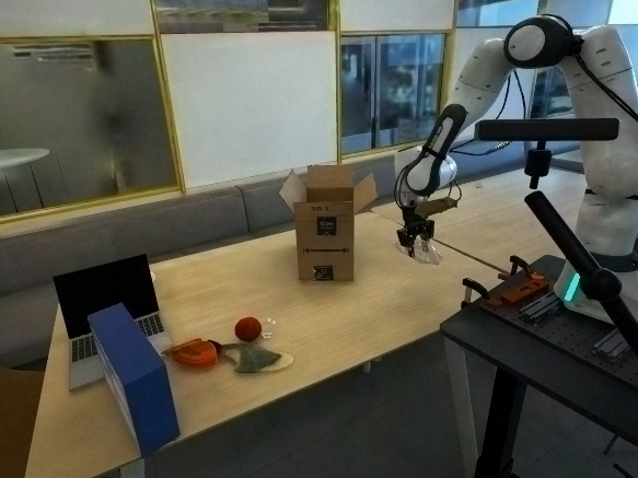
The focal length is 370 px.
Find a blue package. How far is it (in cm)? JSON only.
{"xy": [137, 395], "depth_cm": 73.8}
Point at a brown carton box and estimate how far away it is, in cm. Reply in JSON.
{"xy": [316, 211], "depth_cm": 128.8}
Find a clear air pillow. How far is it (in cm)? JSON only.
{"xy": [426, 252], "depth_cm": 118.6}
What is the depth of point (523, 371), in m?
0.79
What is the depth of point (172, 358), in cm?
105.1
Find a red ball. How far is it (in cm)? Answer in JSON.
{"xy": [245, 329], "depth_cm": 107.8}
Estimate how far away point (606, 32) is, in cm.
75.2
